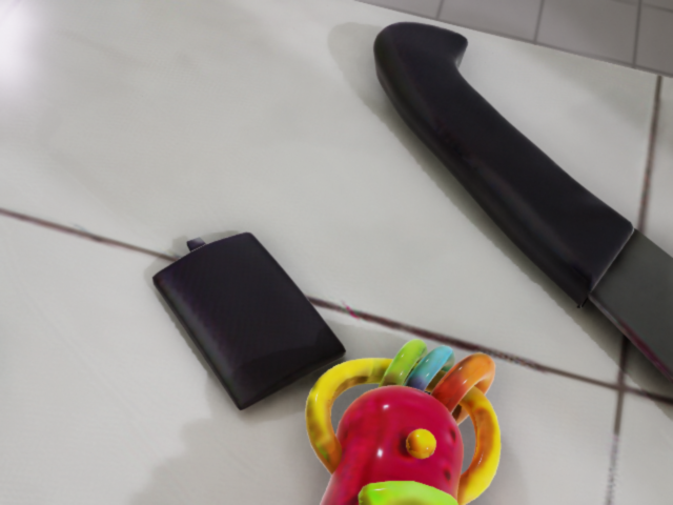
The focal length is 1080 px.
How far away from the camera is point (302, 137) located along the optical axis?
39.6 cm

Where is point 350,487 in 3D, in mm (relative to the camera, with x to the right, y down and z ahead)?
(4, 59, 271)

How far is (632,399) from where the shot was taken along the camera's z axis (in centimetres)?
33.9

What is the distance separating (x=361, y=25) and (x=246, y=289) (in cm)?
14.9

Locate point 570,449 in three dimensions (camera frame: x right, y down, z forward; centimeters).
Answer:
(7.1, 5.9, 32.5)

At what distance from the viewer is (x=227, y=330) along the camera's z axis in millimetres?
331

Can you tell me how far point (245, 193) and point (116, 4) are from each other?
4.40 inches

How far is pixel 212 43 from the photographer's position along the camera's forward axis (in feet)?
1.39

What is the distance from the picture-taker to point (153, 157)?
1.256 ft

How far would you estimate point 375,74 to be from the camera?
42.2 centimetres

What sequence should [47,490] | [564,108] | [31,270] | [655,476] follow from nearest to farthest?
[47,490], [655,476], [31,270], [564,108]

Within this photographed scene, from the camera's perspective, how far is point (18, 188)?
368 mm

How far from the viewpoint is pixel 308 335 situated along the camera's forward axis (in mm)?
333

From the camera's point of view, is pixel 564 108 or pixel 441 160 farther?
pixel 564 108

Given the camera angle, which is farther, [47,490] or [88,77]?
[88,77]

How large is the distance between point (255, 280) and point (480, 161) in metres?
0.09

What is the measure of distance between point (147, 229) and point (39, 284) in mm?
40
